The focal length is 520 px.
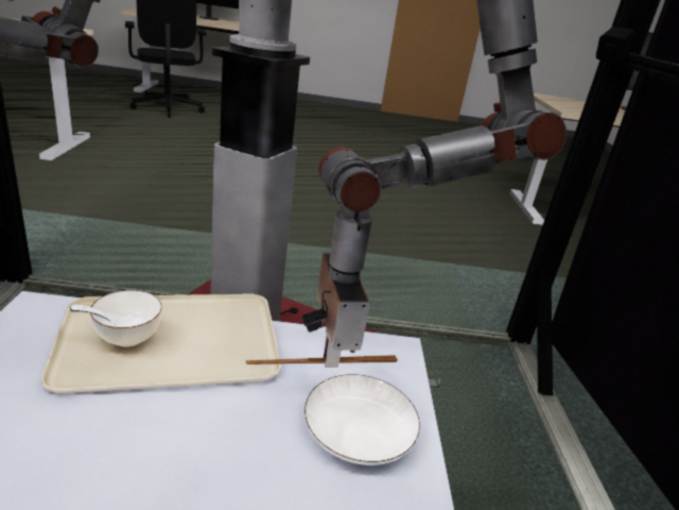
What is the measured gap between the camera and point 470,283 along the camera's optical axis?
258.1cm

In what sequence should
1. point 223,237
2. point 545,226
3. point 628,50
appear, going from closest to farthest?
point 223,237 < point 628,50 < point 545,226

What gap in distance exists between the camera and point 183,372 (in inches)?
34.73

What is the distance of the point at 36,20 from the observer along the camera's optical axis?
116.9 centimetres

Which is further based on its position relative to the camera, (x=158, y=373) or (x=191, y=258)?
(x=191, y=258)

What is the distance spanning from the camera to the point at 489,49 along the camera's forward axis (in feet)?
2.66

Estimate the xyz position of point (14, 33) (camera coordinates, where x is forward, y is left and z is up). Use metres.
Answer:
(1.003, 0.631, 0.430)

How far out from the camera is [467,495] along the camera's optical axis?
1.47 m

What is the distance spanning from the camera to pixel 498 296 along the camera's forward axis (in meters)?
2.50

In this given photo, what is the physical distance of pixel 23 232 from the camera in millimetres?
1984

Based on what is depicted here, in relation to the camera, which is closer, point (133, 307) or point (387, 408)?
point (387, 408)

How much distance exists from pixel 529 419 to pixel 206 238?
1.71 m

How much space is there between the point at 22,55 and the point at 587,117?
5.258 ft

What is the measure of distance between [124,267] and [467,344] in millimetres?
1518

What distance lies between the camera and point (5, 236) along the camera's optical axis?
1.92 m

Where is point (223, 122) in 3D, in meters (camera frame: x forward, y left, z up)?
(1.098, 0.247, 0.281)

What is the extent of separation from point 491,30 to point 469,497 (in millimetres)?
1239

